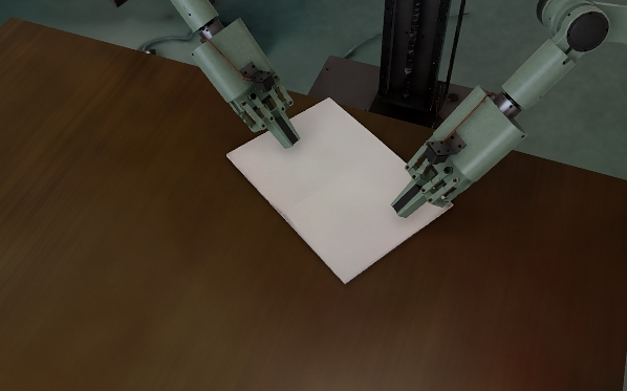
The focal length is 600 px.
Q1. In this picture, how far from the camera is pixel (x=308, y=123), in cm?
A1. 102.7 centimeters

Q2. Q: distance between pixel (x=308, y=123) and pixel (x=524, y=82), in cm?
A2. 38.2 centimeters

Q3. Length of the straight line joining pixel (x=431, y=14) and pixel (x=608, y=23), in cm?
A3. 64.7 centimeters

Q4. Which sits closer to the camera, pixel (x=591, y=2) or pixel (x=366, y=129), in this frame?
A4. pixel (x=591, y=2)

Q5. Say the depth of pixel (x=524, y=82). Measure in cm.
A5. 76.5 centimeters

